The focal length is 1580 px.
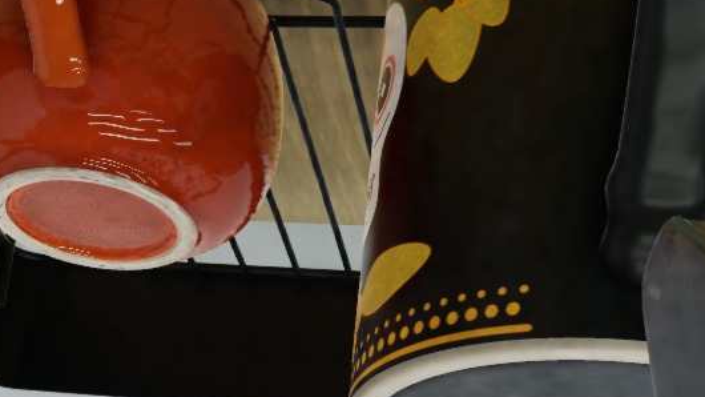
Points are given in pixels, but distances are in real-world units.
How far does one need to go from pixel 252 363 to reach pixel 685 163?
0.922 ft

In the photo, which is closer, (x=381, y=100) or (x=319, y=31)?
(x=381, y=100)

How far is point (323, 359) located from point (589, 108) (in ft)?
0.80

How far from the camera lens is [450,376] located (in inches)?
11.65

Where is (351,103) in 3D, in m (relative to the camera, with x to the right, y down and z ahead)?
(0.000, -0.029, 0.479)

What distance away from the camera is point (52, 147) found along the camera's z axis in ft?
1.14

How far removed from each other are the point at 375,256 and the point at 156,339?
0.762ft

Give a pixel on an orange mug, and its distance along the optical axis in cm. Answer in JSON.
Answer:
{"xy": [76, 55], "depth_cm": 33.9}

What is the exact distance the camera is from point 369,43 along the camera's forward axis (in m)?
0.45

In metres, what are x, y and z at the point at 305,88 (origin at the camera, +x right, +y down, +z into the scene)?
(-0.014, -0.033, 0.474)

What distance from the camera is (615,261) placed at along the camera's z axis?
0.27 metres

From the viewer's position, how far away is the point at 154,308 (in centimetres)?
53.7

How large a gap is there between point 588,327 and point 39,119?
0.14m

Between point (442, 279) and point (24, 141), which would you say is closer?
point (442, 279)

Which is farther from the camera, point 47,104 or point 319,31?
point 319,31

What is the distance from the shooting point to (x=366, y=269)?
1.044 feet

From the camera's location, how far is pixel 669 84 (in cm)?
25.5

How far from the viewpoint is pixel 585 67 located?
295mm
